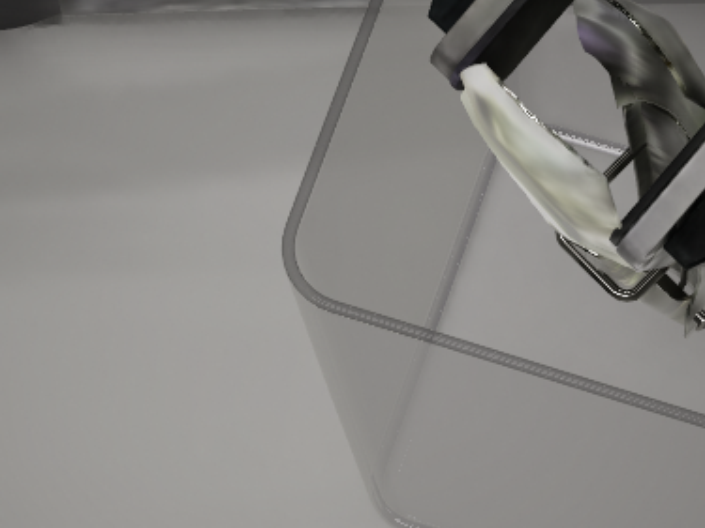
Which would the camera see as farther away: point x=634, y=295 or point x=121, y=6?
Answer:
Point x=121, y=6
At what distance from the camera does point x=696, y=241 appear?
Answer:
About 22.1 inches
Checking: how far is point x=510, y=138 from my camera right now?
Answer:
About 21.8 inches
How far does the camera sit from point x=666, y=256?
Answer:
About 22.5 inches
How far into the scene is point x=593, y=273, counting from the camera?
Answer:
About 25.8 inches
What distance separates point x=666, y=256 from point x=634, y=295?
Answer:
About 3.2 inches
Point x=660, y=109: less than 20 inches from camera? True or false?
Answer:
False
